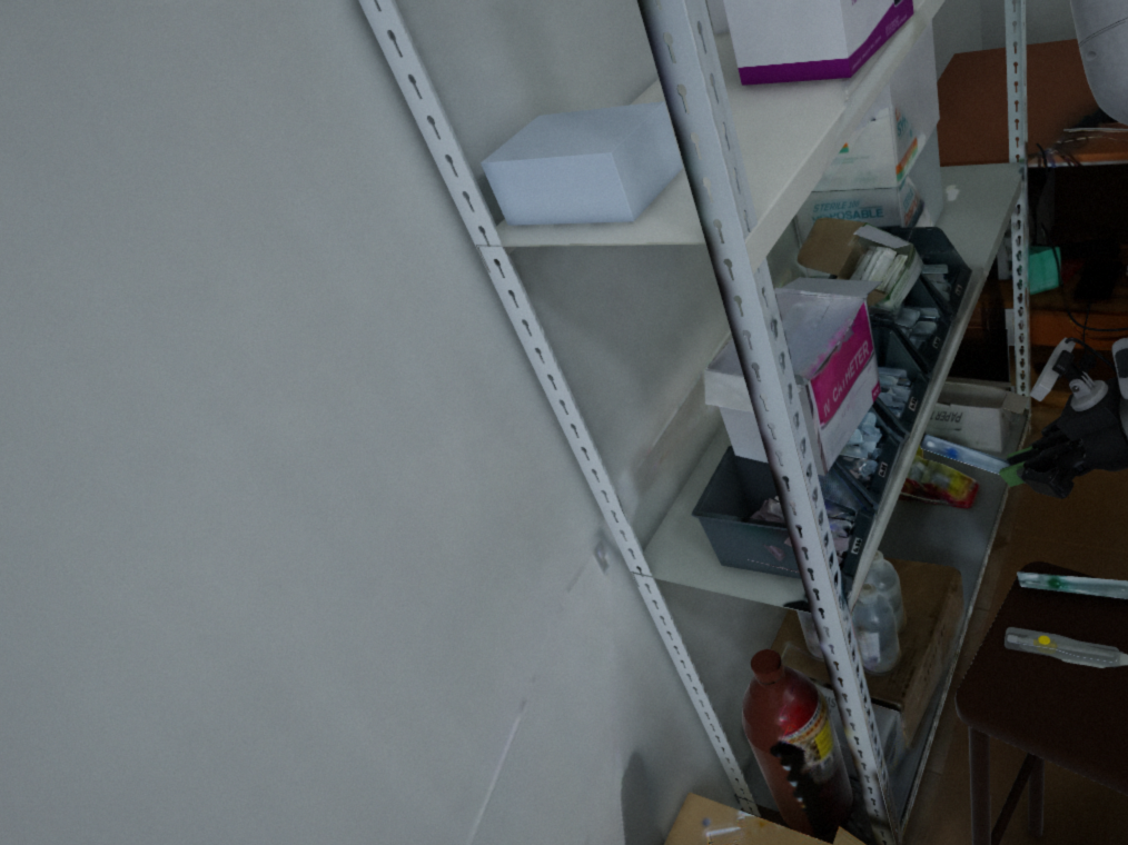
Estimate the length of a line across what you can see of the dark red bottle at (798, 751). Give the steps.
Actual size ≈ 13.8 cm
Edge pixels: (759, 766), (837, 737)
Size in pixels = sqrt((837 - 759)^2 + (766 - 737)^2) = 83 px
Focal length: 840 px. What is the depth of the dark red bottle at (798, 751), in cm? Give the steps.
Distance = focal length * actual size / size in pixels = 840 * 13.8 / 83 = 139.7 cm
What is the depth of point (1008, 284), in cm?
208.8
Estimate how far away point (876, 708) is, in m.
1.524
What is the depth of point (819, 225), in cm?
136.9
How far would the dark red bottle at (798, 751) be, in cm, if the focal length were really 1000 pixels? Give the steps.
Distance = focal length * actual size / size in pixels = 1000 * 13.8 / 83 = 166.3 cm
